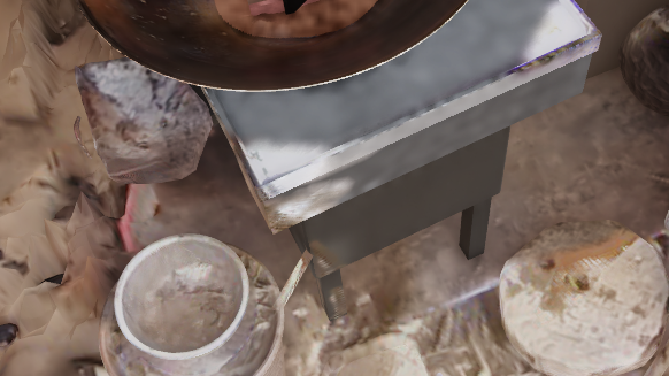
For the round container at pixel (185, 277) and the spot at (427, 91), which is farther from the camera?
round container at pixel (185, 277)
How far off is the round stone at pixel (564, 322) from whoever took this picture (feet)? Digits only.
5.5
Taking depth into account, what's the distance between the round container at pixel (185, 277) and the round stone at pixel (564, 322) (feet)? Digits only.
2.2
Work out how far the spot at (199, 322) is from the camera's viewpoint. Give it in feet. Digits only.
4.7
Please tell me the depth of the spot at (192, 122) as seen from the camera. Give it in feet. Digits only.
4.3
